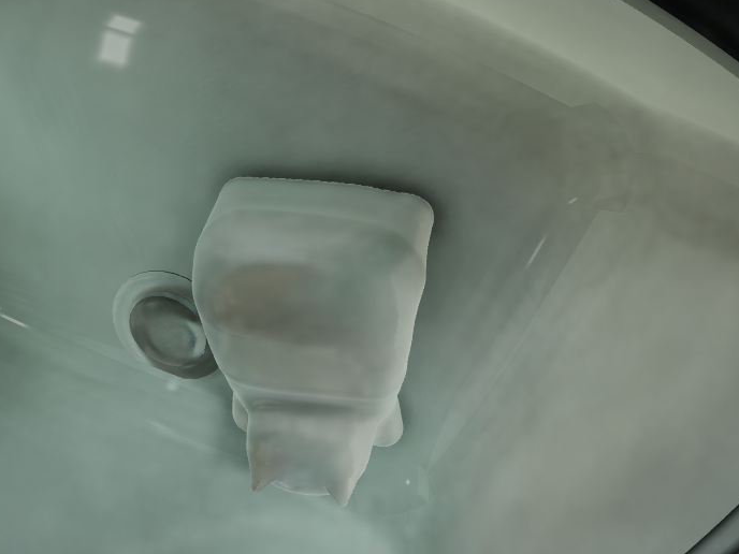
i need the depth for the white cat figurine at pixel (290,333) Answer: Approx. 0.187m.
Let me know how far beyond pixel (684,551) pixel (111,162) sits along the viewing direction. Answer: Approx. 0.105m.
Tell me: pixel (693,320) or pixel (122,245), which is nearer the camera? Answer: Pixel (693,320).
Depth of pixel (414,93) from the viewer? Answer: Approx. 0.221m.
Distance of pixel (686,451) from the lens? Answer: Approx. 0.157m.
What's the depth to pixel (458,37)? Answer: Approx. 0.193m.
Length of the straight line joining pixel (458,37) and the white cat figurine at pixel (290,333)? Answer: Approx. 0.122m.
